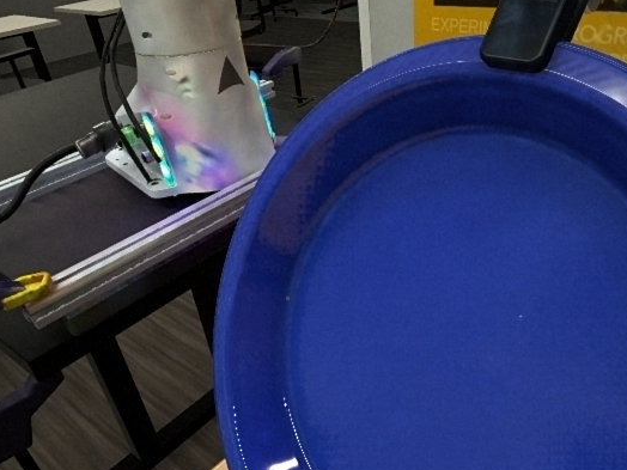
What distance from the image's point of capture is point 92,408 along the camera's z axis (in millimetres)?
1794

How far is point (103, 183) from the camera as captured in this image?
2.375ft

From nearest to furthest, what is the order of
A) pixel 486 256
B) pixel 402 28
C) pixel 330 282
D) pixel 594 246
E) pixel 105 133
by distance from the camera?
pixel 594 246
pixel 486 256
pixel 330 282
pixel 105 133
pixel 402 28

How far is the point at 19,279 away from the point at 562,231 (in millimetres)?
446

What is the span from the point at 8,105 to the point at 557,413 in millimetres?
1210

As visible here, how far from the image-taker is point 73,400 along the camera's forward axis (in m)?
1.840

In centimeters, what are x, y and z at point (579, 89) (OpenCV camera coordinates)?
(7.6, -4.1, 15.6)

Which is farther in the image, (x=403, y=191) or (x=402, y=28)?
(x=402, y=28)

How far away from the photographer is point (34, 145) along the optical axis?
0.936 meters

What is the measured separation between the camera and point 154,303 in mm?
559

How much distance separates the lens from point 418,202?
0.218 metres

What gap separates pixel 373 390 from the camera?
22.2 cm

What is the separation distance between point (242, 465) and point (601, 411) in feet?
0.487

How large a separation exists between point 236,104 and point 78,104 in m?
0.615

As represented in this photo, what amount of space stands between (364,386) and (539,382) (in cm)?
7.5

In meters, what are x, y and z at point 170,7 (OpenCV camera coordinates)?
(-0.130, -0.209, 0.546)

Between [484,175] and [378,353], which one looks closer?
[484,175]

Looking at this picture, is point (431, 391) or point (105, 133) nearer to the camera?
point (431, 391)

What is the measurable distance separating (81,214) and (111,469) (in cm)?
112.4

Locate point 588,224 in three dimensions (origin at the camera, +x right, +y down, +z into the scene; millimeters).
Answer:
(88, -3, 171)

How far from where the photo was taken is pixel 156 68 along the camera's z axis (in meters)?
0.581

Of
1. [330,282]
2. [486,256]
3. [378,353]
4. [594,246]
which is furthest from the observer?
[330,282]

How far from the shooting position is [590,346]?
166 millimetres
